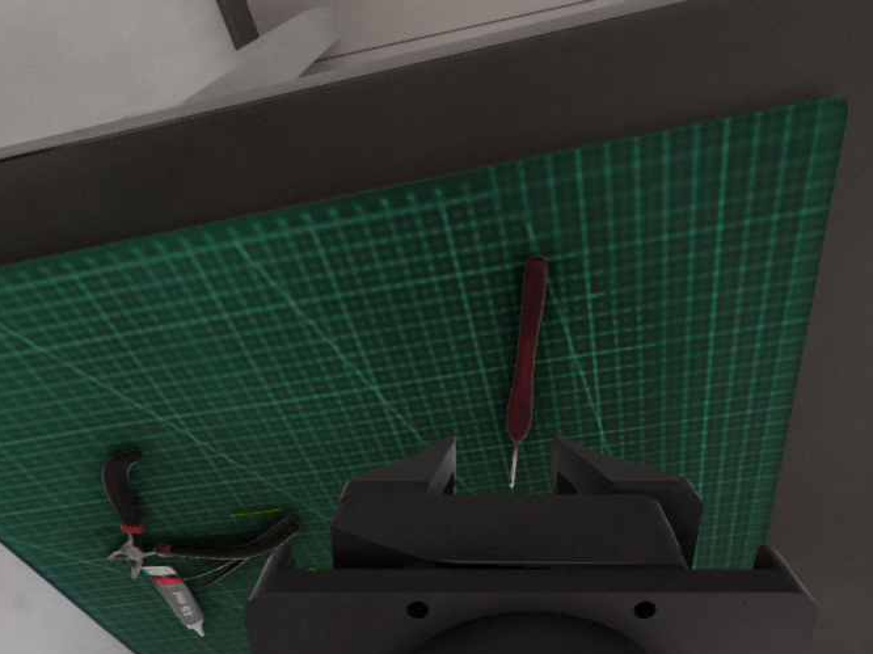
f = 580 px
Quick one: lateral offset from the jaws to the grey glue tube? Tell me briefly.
Probably 19.8 cm left.
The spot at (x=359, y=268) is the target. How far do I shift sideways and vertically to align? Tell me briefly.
5.6 cm left and 5.5 cm up, roughly.
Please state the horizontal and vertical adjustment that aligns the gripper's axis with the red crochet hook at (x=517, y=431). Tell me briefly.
Move 0.9 cm right and 2.6 cm down.
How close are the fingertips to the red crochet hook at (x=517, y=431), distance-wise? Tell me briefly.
Around 6.8 cm, I'd say.
